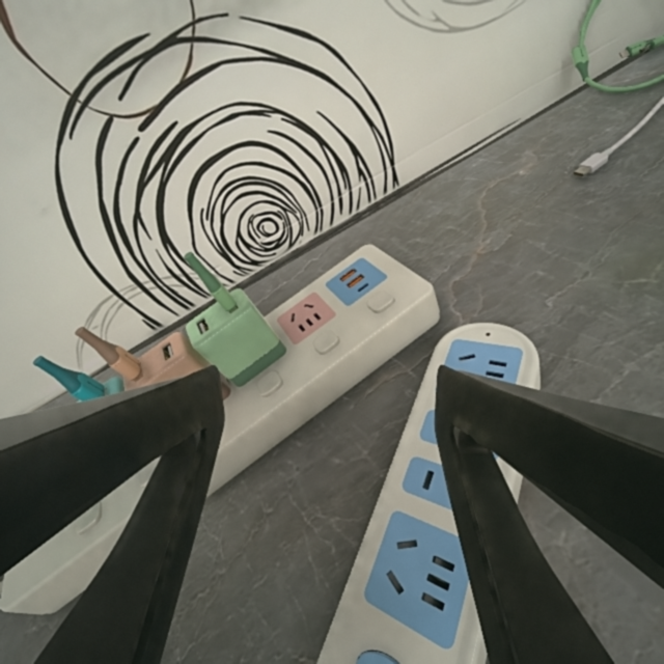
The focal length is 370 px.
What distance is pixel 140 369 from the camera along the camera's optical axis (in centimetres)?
20.0

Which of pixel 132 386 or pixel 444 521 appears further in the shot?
pixel 132 386

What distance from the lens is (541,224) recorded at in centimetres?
26.1

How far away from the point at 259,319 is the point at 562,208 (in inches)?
8.98

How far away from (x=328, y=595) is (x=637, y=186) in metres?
0.314

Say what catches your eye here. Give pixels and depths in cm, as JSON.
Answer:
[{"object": "green plug", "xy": [255, 342], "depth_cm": 21.6}, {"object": "white power strip", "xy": [365, 317], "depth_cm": 22.6}, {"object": "green cable", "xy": [582, 52], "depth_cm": 34.8}]

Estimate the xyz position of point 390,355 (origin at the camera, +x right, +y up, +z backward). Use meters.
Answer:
(0.037, -0.015, -0.235)

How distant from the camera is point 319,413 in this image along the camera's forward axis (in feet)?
0.767

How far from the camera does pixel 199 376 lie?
69 millimetres

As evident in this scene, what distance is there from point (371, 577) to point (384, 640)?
1.9 cm

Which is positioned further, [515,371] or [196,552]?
[196,552]

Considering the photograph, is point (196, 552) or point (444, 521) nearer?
point (444, 521)

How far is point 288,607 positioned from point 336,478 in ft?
0.202

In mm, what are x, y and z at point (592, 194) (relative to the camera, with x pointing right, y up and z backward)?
(185, 97, -261)

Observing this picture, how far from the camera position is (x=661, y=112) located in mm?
286

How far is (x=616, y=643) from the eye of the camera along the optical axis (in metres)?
0.128

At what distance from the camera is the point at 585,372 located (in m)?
0.188

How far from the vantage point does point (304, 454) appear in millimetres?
220
